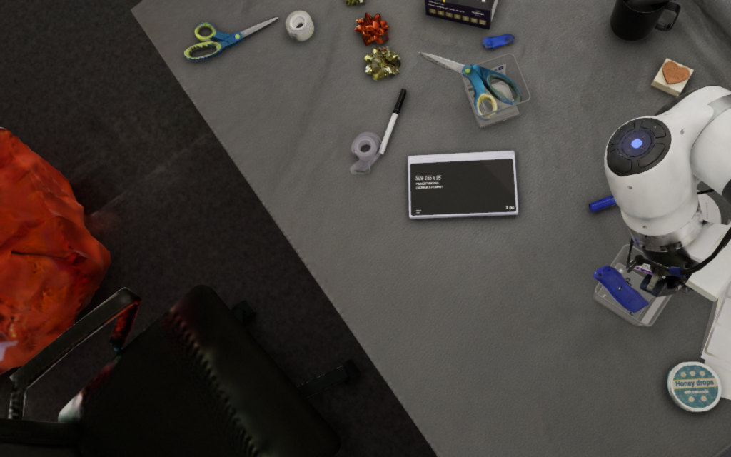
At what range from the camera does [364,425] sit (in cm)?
176.2

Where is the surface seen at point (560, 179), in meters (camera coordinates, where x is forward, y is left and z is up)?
(1.126, -0.350, 0.088)

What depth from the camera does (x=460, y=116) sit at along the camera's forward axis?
1.190 metres

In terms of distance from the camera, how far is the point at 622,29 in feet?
3.744

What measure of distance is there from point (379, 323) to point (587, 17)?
2.309 feet

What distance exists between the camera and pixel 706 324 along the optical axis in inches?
40.44

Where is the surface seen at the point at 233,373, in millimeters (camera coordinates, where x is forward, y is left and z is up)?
(1381, 290, -320)

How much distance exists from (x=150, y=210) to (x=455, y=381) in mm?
1337

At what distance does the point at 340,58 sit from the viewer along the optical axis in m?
1.262

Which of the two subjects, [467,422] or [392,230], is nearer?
[467,422]

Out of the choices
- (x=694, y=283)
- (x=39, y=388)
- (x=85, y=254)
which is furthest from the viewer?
(x=39, y=388)

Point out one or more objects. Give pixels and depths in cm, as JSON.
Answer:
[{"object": "red gift bow", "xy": [373, 23], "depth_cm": 123.5}, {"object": "blue box cutter", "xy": [633, 299], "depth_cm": 102.0}, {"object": "chair", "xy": [183, 408], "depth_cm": 137.9}, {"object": "scissors", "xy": [480, 76], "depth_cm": 112.0}]

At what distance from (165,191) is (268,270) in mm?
453

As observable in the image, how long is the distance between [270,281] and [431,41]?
95.7cm

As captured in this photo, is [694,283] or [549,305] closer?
[694,283]

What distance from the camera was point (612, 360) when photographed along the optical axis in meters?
1.034

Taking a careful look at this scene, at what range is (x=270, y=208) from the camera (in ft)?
3.931

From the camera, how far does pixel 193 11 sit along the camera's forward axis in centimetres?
134.6
